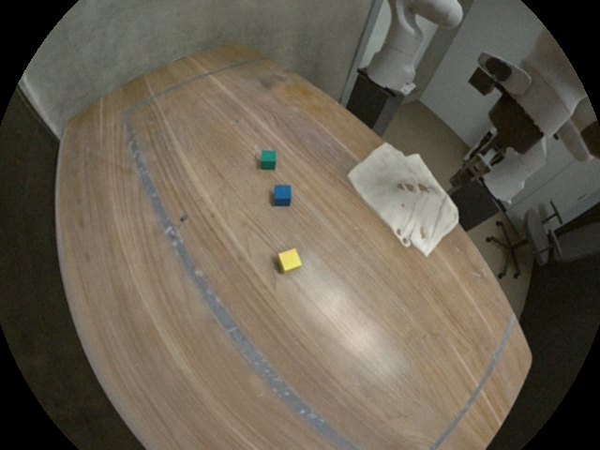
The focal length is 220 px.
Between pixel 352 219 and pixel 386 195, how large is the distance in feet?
0.297

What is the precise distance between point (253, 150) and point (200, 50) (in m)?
0.602

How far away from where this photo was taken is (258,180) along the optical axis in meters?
0.360

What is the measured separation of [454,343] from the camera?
28.5 centimetres

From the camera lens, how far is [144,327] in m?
0.234

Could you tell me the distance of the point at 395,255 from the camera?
33.9cm

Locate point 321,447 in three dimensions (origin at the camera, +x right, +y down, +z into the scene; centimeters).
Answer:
(3.1, 32.3, 19.6)

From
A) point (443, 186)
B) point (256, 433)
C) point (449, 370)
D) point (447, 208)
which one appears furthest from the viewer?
point (443, 186)

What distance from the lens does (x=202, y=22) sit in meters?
0.464

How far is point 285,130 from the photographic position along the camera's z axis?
1.376ft

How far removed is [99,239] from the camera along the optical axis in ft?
0.881

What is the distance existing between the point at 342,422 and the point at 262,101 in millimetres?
641

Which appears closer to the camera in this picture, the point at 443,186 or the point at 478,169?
the point at 478,169

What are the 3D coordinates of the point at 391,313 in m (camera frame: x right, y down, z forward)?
(0.142, 0.137, 0.298)

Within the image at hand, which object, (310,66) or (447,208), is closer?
(447,208)

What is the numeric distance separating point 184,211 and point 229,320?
18.4 cm

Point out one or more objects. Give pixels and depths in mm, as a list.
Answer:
- white cloth (370, 174): 396 mm
- blue cube (280, 194): 325 mm
- yellow cube (292, 259): 287 mm

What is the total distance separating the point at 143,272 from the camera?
266 mm
